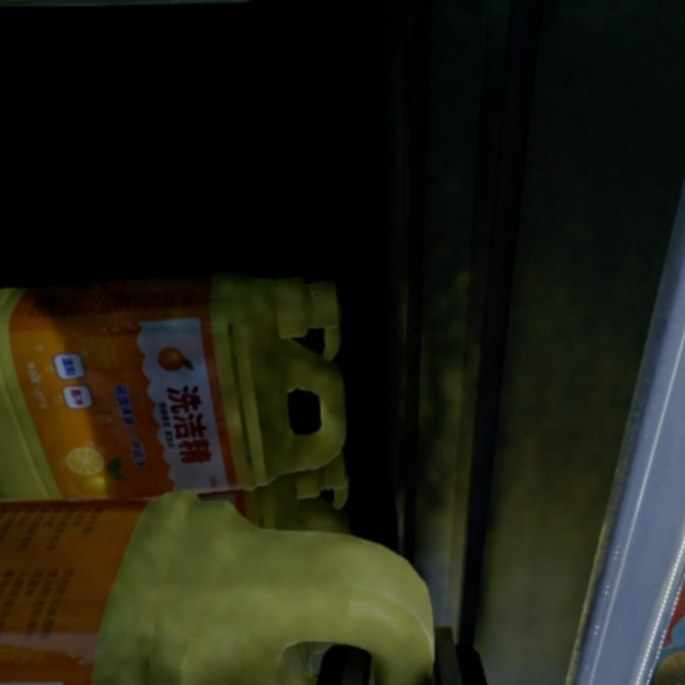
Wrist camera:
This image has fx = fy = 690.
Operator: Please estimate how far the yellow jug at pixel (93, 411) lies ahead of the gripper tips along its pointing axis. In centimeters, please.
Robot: about 20.9cm
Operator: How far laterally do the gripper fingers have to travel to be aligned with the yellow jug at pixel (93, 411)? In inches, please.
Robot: left by 6.9in
